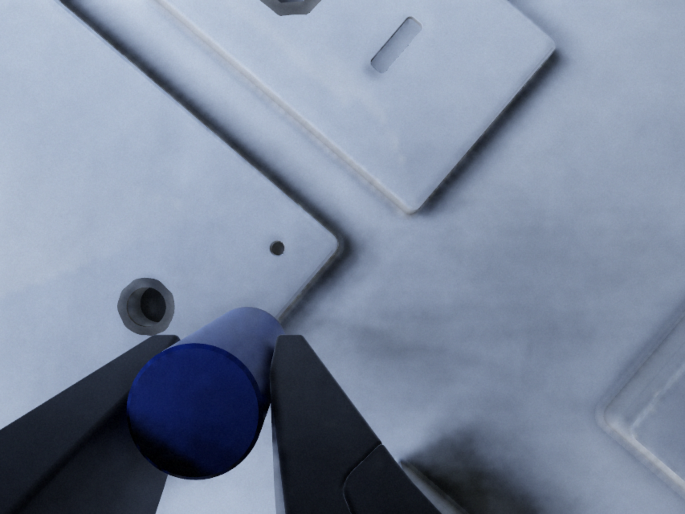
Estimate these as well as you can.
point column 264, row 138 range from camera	140mm.
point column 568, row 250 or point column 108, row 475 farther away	Point column 568, row 250.
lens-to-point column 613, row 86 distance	142mm.
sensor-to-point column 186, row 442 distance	68mm.
